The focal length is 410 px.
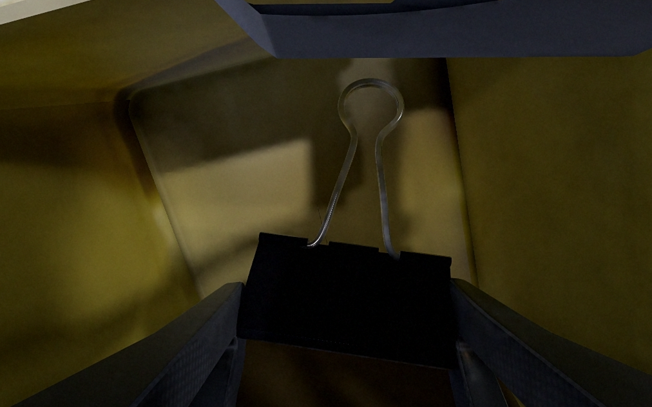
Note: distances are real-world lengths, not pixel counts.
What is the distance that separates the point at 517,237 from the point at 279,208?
8.3cm

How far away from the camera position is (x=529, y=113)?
0.098 m

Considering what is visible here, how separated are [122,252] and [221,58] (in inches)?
2.54

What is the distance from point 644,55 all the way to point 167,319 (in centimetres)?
14.2

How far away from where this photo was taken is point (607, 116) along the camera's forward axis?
0.073 m

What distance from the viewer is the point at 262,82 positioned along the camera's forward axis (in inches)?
5.68

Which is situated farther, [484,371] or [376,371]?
[376,371]

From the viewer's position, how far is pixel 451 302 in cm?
10.1

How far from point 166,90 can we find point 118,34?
3.35 inches

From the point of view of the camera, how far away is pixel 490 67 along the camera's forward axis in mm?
111

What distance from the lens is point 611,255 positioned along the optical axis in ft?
0.268

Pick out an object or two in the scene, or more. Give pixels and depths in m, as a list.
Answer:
- large black binder clip (310,278): 0.104 m

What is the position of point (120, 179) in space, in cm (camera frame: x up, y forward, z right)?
(0.7, 13.1, -6.5)

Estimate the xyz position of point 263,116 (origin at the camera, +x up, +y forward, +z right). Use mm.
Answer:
(31, 148, -23)

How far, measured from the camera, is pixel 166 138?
14.9 cm

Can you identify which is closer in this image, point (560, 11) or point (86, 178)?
point (560, 11)

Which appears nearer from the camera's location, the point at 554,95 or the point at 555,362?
the point at 555,362

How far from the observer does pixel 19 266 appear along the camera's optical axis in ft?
0.284
